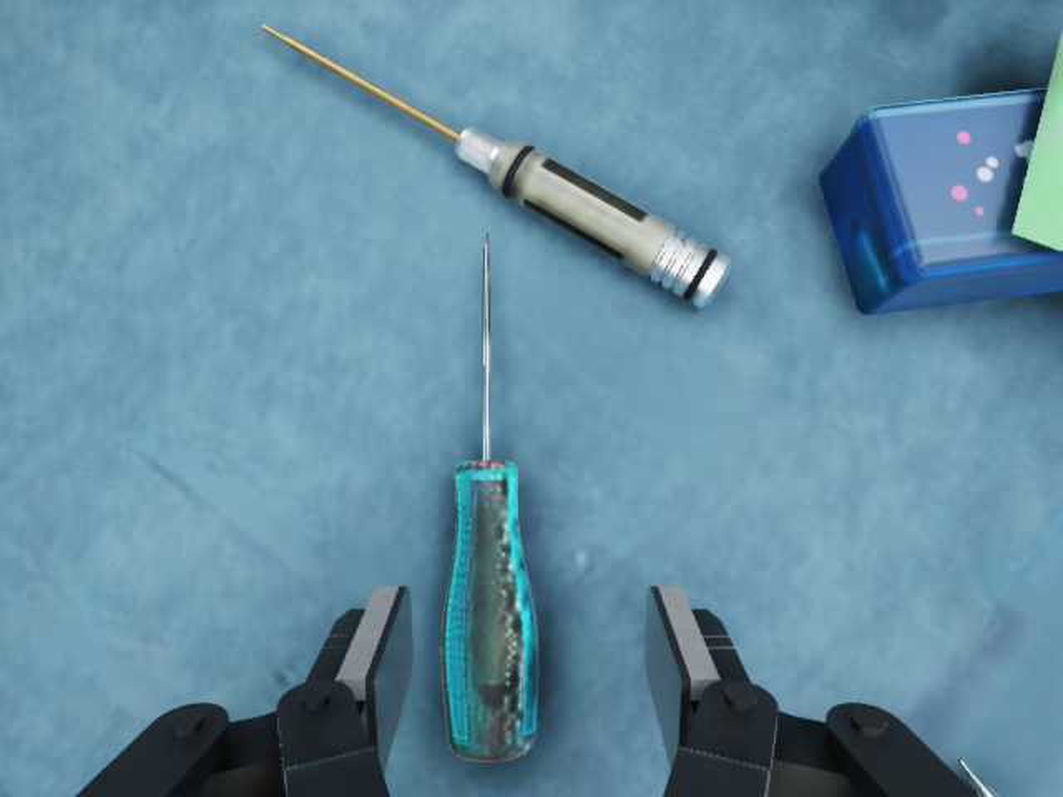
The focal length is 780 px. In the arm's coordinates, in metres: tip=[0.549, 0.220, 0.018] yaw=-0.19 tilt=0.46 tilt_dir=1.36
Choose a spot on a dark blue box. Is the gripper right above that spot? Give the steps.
Dark blue box: pixel (852, 220)
Where the gripper would land: (527, 619)
Offset right in the image ~ 0.099 m
Offset up in the image ~ 0.118 m
Image right, in the arm's axes = (cos(yaw), sin(yaw)) = (cos(-0.19), sin(-0.19)) = (0.982, -0.189)
Image up, in the arm's axes = (-sin(yaw), cos(yaw)) = (0.189, 0.982)
Move = offset right * image right + offset up * image up = 0.099 * (0.982, -0.189) + 0.118 * (0.189, 0.982) = (0.120, 0.097) m
New position = tip + move = (0.549, 0.220) + (0.120, 0.097) = (0.669, 0.317) m
Distance to move = sqrt(0.120**2 + 0.097**2) = 0.154 m
Lined up (within 0.02 m)? 0.154 >= 0.02, so no
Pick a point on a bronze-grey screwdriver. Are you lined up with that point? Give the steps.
Bronze-grey screwdriver: pixel (545, 185)
Where the gripper would land: (527, 619)
Offset right in the image ~ 0.005 m
Offset up in the image ~ 0.128 m
Image right, in the arm's axes = (cos(yaw), sin(yaw)) = (cos(-0.19), sin(-0.19)) = (0.982, -0.189)
Image up, in the arm's axes = (-sin(yaw), cos(yaw)) = (0.189, 0.982)
Move = offset right * image right + offset up * image up = 0.005 * (0.982, -0.189) + 0.128 * (0.189, 0.982) = (0.029, 0.125) m
New position = tip + move = (0.549, 0.220) + (0.029, 0.125) = (0.578, 0.345) m
Distance to move = sqrt(0.029**2 + 0.125**2) = 0.128 m
Lined up (within 0.02 m)? 0.128 >= 0.02, so no
